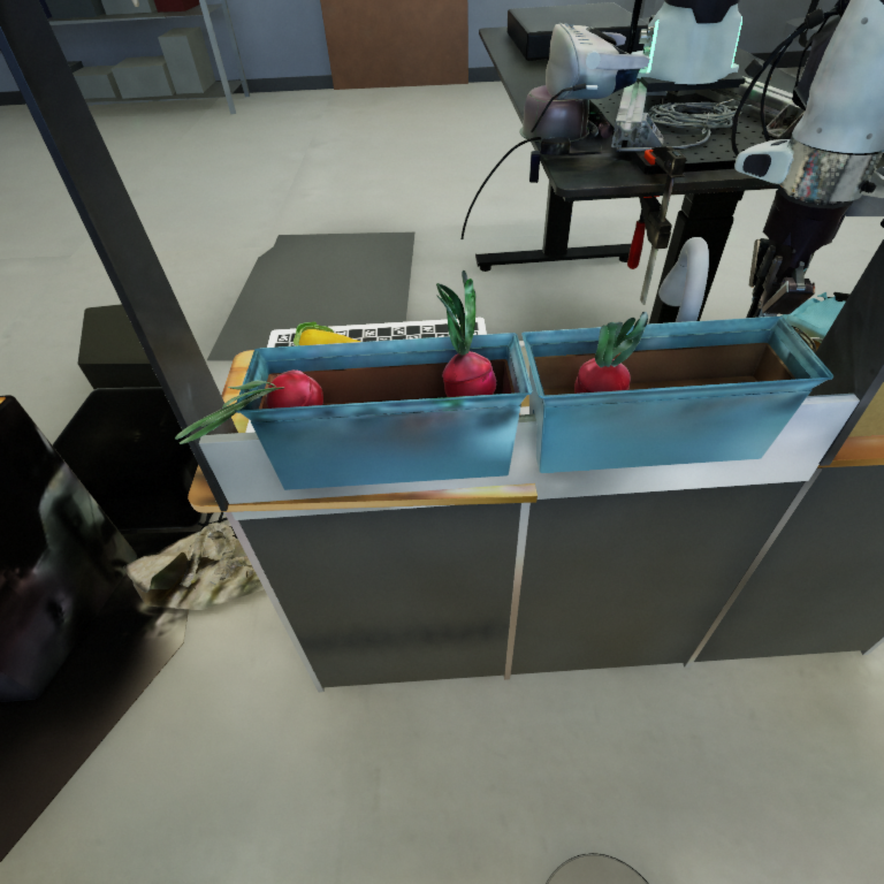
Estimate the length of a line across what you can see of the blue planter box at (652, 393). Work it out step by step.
Physical size: about 25.6 cm
Endpoints: (529, 402), (820, 383)
Size in the image = sqrt((820 - 529)^2 + (402 - 383)^2) = 292 px
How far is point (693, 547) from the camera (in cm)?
75.6
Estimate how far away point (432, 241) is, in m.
2.285
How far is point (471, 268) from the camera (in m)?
2.117
